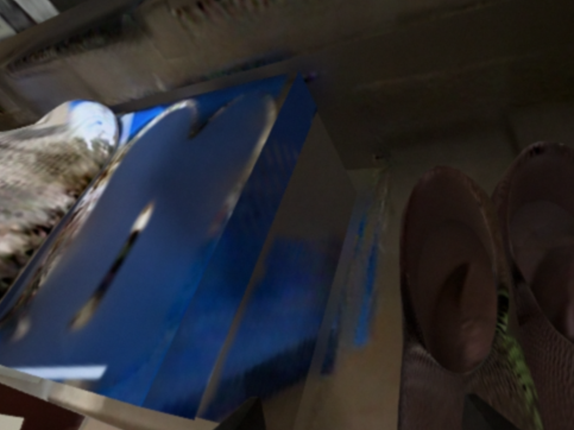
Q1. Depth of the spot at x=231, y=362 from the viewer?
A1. 215 millimeters

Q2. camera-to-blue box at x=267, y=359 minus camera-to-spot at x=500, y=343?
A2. 82 millimeters

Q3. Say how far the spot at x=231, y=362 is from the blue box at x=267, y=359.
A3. 37 millimeters

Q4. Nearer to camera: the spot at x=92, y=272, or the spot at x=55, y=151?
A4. The spot at x=92, y=272

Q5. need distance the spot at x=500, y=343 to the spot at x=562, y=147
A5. 150 millimeters

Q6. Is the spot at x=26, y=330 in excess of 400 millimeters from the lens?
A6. No

